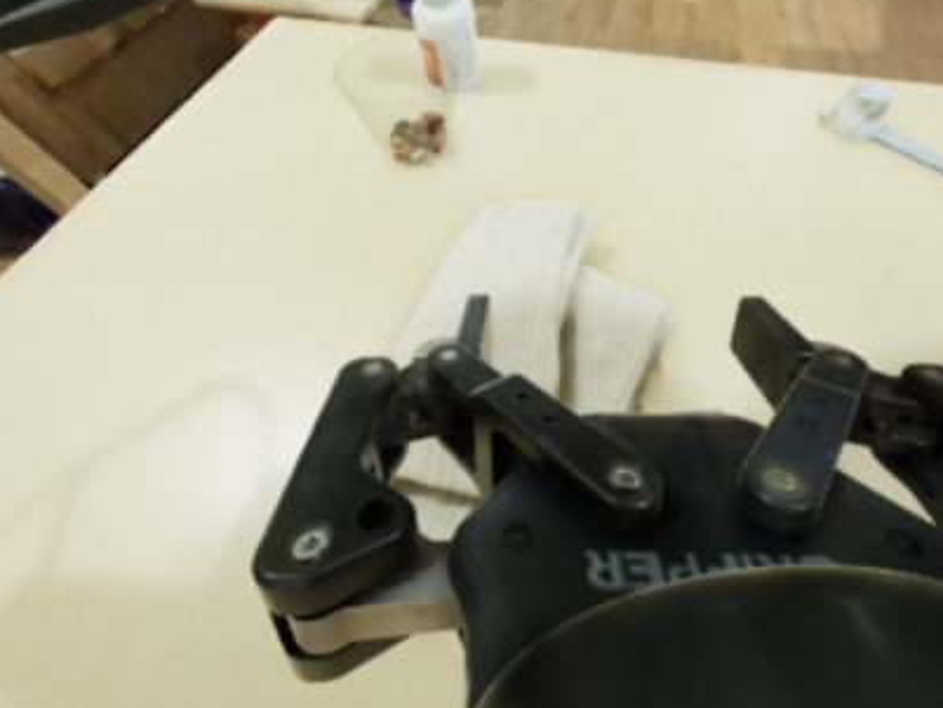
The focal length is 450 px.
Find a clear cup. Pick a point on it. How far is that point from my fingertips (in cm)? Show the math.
Where the fingertips would meet: pixel (609, 304), depth ≈ 17.2 cm
Clear cup: pixel (422, 104), depth ≈ 29.6 cm
Ahead = object depth - fingertip depth = 29.6 - 17.2 = 12.4 cm
Right of the fingertips ≈ -9.9 cm
Down from the fingertips ≈ -13.2 cm
Distance = √(ahead² + right² + down²) = √(12.4² + (-9.9)² + (-13.2)²) = 20.6 cm
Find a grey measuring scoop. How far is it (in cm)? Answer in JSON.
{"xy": [871, 107], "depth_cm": 34.1}
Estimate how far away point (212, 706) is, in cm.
18.1
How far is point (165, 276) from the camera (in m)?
0.300
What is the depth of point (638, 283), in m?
0.289
